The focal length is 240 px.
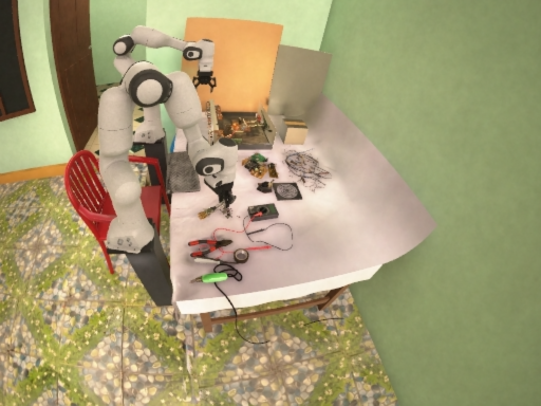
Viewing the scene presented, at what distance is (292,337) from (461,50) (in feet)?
5.959

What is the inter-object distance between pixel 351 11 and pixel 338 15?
0.572ft

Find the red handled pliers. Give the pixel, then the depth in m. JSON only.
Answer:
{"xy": [223, 242], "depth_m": 1.003}

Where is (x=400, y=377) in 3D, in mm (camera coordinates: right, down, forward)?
(820, 1099, 1102)

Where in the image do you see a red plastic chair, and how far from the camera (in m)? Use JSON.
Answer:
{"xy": [99, 220], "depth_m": 0.995}

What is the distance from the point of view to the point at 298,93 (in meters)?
1.847

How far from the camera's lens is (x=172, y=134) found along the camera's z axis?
6.819ft

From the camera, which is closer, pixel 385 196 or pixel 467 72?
pixel 467 72

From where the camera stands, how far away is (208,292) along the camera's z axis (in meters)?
0.850

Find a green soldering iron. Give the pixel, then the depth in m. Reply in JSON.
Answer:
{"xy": [217, 278], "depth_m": 0.867}

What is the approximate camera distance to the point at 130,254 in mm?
916

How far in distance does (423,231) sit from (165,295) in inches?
56.98

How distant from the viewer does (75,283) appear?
4.216 ft

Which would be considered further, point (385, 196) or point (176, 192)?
point (385, 196)

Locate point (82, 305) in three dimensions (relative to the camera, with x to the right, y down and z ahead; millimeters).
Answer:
(-1270, 691, 1208)

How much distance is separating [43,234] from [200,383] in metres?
1.755

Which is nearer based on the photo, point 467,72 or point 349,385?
point 467,72

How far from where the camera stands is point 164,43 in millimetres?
1066

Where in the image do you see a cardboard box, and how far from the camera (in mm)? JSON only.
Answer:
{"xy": [293, 132], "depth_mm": 1584}

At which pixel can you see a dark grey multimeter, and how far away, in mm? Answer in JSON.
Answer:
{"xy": [259, 211], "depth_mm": 1133}

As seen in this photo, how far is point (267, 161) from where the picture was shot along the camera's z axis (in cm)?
147.1

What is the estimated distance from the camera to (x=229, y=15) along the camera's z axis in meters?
1.438
